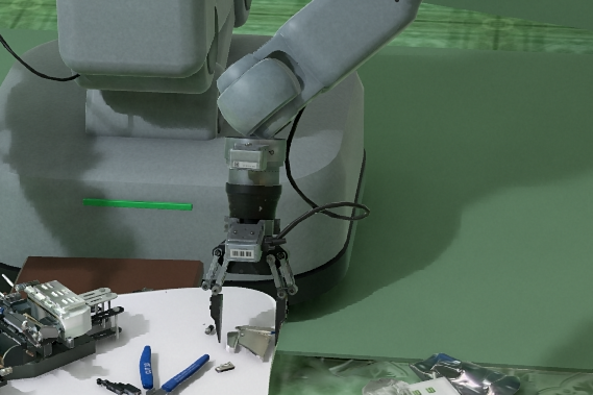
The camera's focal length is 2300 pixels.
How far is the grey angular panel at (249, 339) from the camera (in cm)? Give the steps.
True size: about 5.5 cm
Opposite edges: (227, 334), (268, 344)
Size in the image = sqrt((268 - 227)^2 + (344 - 334)^2) = 42 px
Distance = focal length * true size / size in the image = 2300 * 5.5 / 42 = 301.2 cm
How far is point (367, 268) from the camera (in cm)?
356.8
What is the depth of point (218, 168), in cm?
331.9
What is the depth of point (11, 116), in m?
3.482
